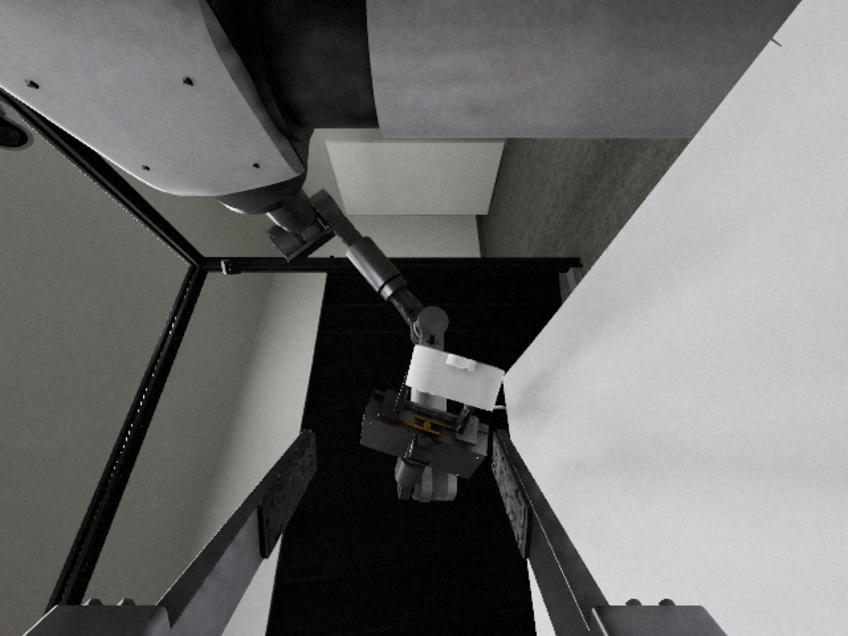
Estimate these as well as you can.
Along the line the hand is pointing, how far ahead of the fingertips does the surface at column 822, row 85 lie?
Approx. 0.3 inches.
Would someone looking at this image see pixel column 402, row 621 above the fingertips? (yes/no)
No.
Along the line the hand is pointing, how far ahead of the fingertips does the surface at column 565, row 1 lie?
Approx. 6.3 inches.
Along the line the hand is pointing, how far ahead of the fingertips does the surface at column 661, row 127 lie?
Approx. 9.0 inches.
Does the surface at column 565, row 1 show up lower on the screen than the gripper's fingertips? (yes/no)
No.
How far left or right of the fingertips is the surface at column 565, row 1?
Should be 5.4 inches to the right.
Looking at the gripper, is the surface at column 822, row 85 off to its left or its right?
Right, that's it.
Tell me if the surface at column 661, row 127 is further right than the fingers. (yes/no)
yes
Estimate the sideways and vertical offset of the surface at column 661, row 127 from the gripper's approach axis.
Go 11.3 inches to the right and 10.2 inches up.
